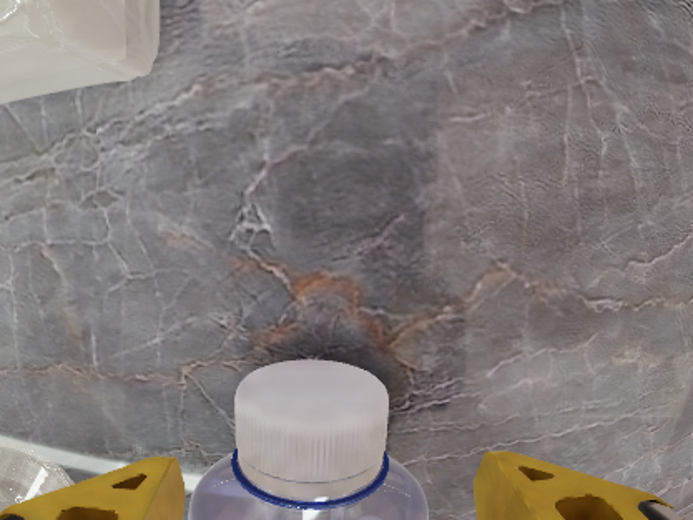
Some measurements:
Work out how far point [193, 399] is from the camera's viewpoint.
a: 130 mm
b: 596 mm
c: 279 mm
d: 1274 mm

a: 130 mm

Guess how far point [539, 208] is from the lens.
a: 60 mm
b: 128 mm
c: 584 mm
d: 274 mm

b: 128 mm

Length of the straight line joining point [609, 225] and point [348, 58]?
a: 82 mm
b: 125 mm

a: 82 mm

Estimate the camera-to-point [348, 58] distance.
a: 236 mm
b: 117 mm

b: 117 mm

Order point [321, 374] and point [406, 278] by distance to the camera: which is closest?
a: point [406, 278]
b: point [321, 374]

b: point [321, 374]

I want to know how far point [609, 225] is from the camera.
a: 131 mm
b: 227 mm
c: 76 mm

a: 131 mm

